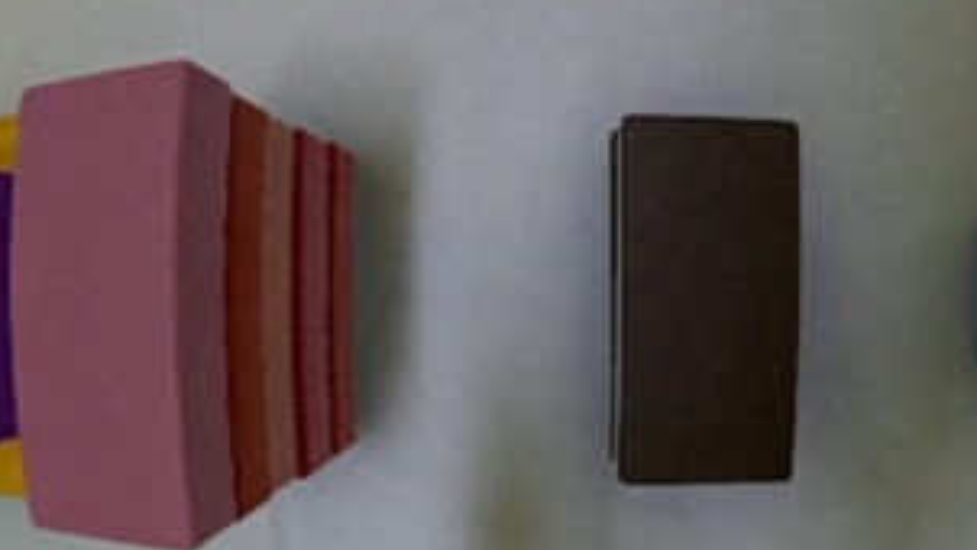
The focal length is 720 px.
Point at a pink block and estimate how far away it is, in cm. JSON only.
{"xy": [150, 338], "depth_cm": 7.3}
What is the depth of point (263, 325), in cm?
9.9
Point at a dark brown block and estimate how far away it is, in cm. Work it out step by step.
Pixel: (697, 334)
Edge pixels: (706, 484), (711, 116)
Apparent size = sqrt((711 - 706)^2 + (484 - 116)^2) = 368 px
Actual size: about 5.9 cm
Depth = focal length * actual size / apparent size = 720 * 5.9 / 368 = 11.5 cm
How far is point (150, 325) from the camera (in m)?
0.07
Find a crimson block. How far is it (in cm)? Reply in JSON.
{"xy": [305, 318], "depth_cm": 11.4}
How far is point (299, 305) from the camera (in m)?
0.11
